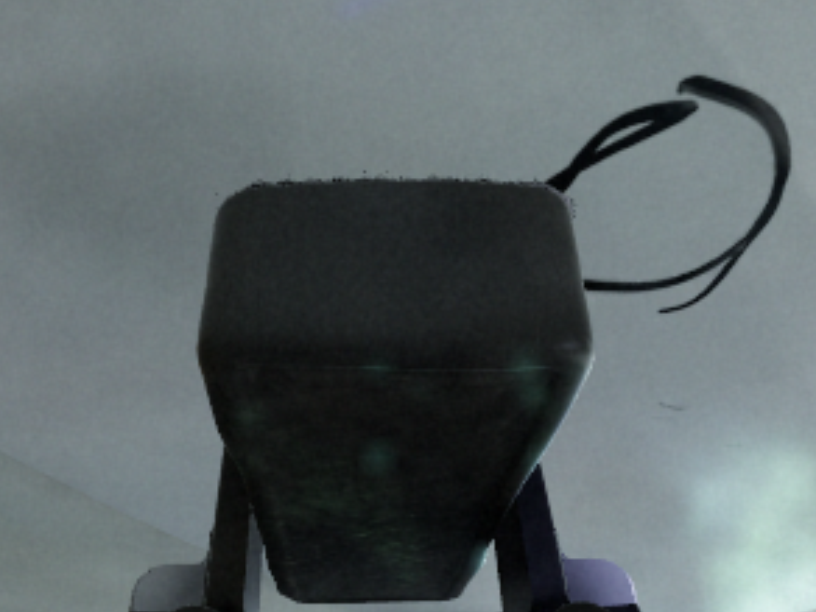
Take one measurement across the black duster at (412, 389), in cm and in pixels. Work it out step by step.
True span ~ 4.7 cm
Opposite edges: (207, 389), (581, 389)
Span in the image = 581 - 207 = 374 px
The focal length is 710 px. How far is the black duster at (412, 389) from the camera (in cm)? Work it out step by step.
Depth = focal length * true span / span in the image = 710 * 4.7 / 374 = 8.9 cm
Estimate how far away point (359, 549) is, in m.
0.138
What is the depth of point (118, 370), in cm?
24.3
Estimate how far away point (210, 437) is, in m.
0.284
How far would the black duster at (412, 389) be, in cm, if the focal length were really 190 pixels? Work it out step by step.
Depth = focal length * true span / span in the image = 190 * 4.7 / 374 = 2.4 cm
